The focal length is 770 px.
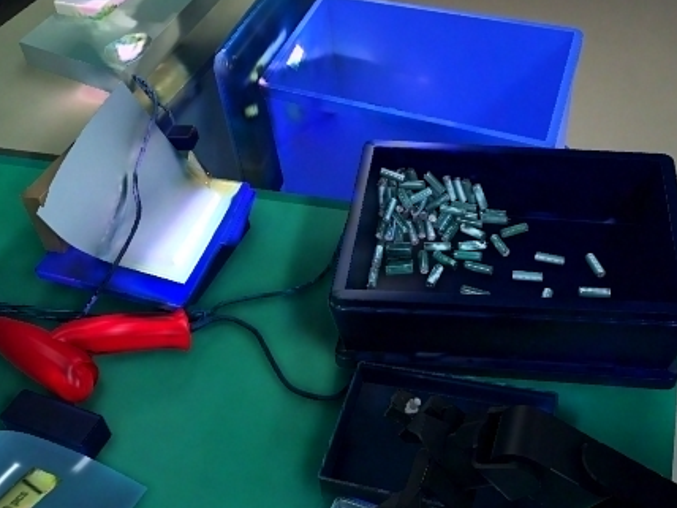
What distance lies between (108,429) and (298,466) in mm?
263

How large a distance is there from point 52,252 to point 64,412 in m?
0.337

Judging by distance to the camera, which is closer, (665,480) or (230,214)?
(665,480)

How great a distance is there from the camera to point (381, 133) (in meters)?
1.442

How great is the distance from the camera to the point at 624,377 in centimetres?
98.7

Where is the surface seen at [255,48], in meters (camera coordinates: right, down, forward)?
(-0.170, -0.418, 1.567)

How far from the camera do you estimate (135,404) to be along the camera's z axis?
41.67 inches

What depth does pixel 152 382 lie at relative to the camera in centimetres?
108.6

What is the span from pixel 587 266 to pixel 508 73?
661mm

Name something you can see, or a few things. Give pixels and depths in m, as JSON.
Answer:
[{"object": "small dark box", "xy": [46, 423], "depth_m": 0.994}, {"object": "black case", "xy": [642, 209], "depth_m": 1.182}, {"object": "capacitors", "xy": [459, 212], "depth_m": 1.229}]

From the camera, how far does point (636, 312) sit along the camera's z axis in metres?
0.917

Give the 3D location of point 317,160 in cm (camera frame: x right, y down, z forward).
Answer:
(-4.5, -19.2, 158.8)

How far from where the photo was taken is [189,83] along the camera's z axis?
1752 millimetres

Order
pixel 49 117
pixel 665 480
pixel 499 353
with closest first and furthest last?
1. pixel 665 480
2. pixel 499 353
3. pixel 49 117

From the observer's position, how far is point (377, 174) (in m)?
1.246

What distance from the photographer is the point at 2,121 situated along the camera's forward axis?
1710 mm

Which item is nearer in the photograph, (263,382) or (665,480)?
(665,480)

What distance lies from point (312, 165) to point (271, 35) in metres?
0.292
